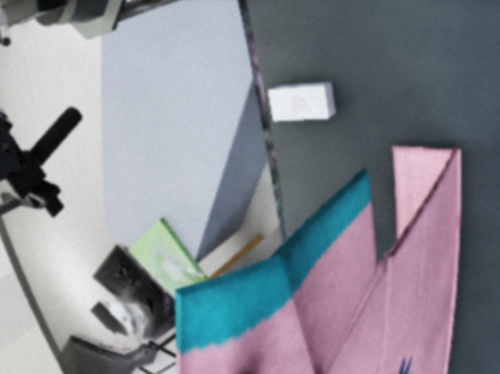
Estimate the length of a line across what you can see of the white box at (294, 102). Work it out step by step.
Physical size: about 7.1 cm
Endpoints: (270, 104), (334, 99)
Size in pixels = sqrt((334 - 270)^2 + (104 - 99)^2) = 64 px
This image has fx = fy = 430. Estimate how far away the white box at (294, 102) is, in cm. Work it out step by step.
Depth = focal length * physical size / size in pixels = 430 * 7.1 / 64 = 47.7 cm
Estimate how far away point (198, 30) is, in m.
1.045
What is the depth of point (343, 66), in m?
0.421
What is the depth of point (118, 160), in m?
1.443
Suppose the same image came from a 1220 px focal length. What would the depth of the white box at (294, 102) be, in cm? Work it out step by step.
Depth = focal length * physical size / size in pixels = 1220 * 7.1 / 64 = 135.3 cm
